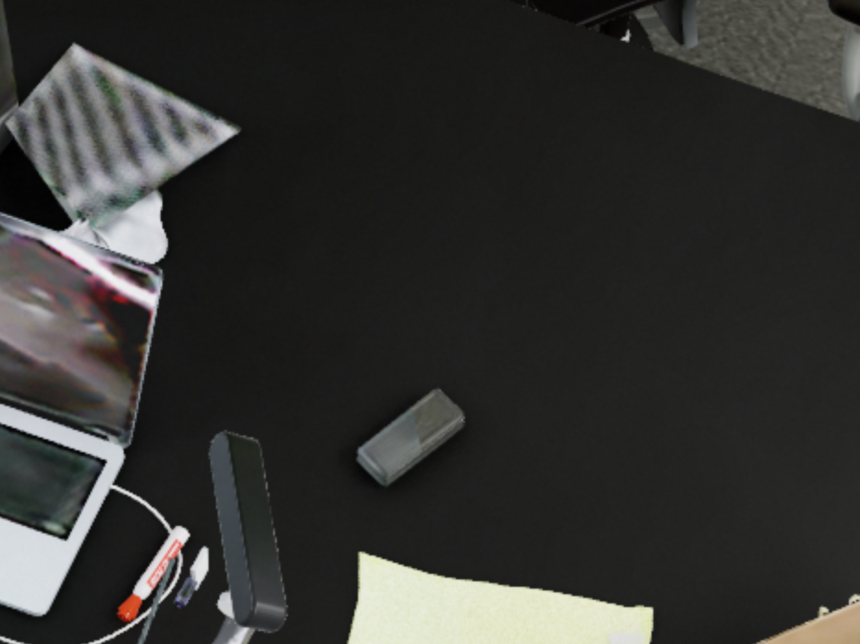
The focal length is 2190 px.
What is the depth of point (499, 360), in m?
2.56
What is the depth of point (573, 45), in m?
2.79
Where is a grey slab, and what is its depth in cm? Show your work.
Pixel: (384, 460)
Edges: (367, 472), (454, 404)
Apparent size = √((454 - 367)² + (472 - 404)²) = 110 px
Actual size ≈ 12.9 cm
Depth = focal length × actual size / apparent size = 2190 × 12.9 / 110 = 256.8 cm
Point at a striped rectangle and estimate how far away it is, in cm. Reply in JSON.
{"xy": [93, 111], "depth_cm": 265.5}
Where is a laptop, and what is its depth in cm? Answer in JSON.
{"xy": [43, 449], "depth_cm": 244.4}
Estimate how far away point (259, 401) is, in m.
2.51
